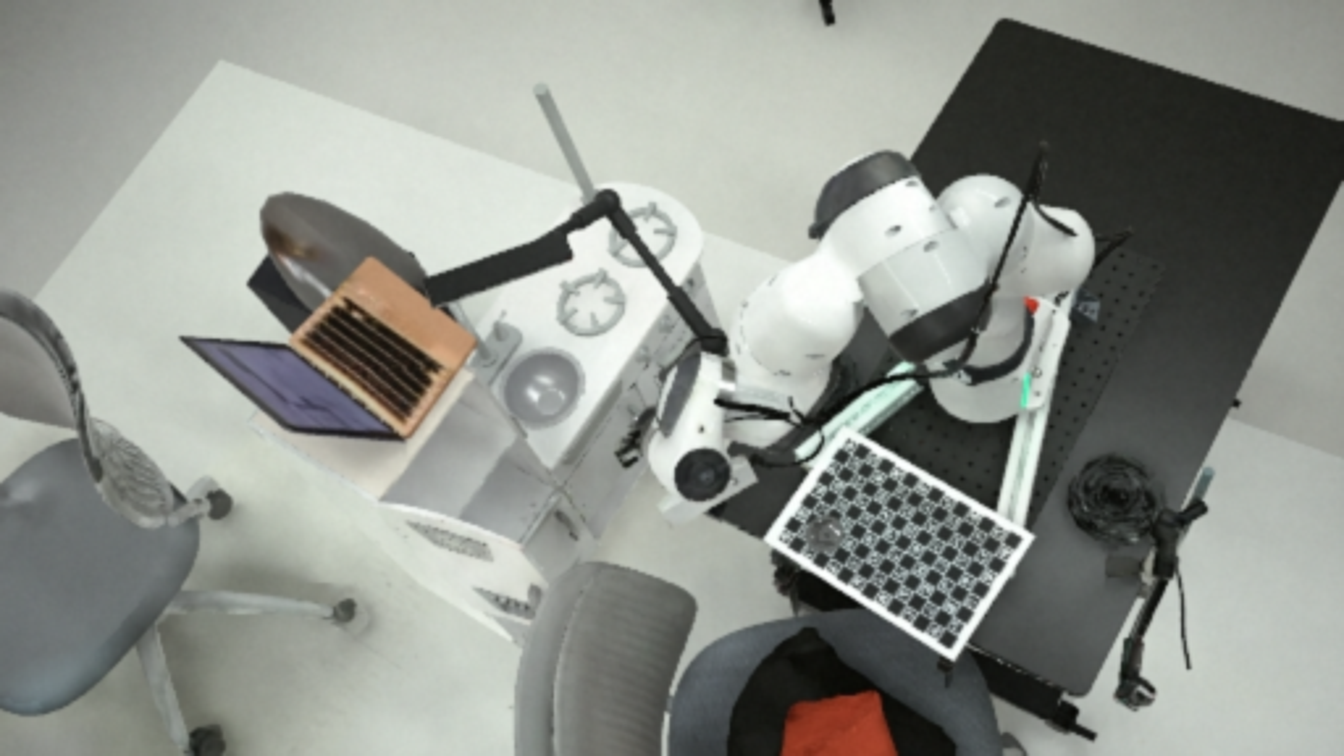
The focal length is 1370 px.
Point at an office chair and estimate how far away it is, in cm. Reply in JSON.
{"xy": [61, 618], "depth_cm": 248.9}
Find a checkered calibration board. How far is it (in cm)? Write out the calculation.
Pixel: (959, 552)
Edges: (806, 480), (994, 598)
Size in the image = sqrt((994 - 806)^2 + (598 - 480)^2) = 222 px
True size ≈ 30.2 cm
Depth = focal length * true size / size in the image = 1370 * 30.2 / 222 = 186.4 cm
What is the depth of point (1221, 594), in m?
2.559
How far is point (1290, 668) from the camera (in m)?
2.477
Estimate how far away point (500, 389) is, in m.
2.515
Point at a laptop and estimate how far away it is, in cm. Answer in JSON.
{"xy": [360, 339], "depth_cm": 215.1}
